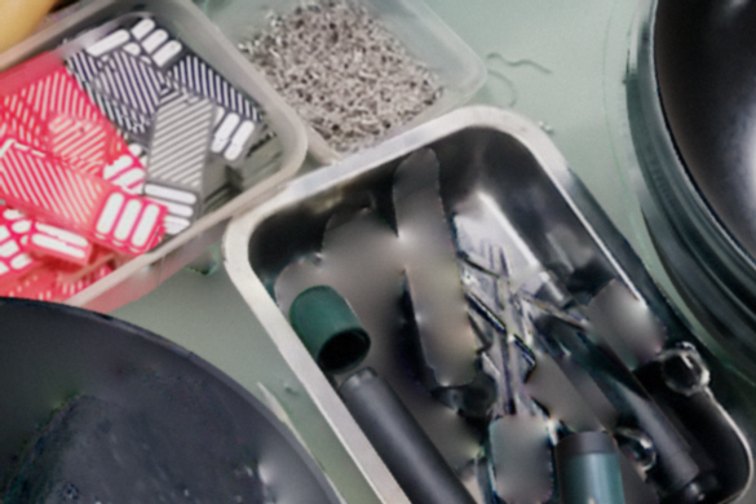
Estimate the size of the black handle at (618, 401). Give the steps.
Actual size ≈ 12.5 cm
Endpoints: (528, 280), (683, 487)
Size in pixels = √((683 − 528)² + (487 − 280)²) = 259 px
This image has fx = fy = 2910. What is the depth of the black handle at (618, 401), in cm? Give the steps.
Distance = focal length × actual size ÷ size in pixels = 2910 × 12.5 ÷ 259 = 140.4 cm
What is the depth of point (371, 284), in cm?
141.9
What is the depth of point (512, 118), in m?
1.449
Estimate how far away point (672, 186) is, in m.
1.343
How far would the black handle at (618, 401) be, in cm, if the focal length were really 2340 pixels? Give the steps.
Distance = focal length × actual size ÷ size in pixels = 2340 × 12.5 ÷ 259 = 112.9 cm
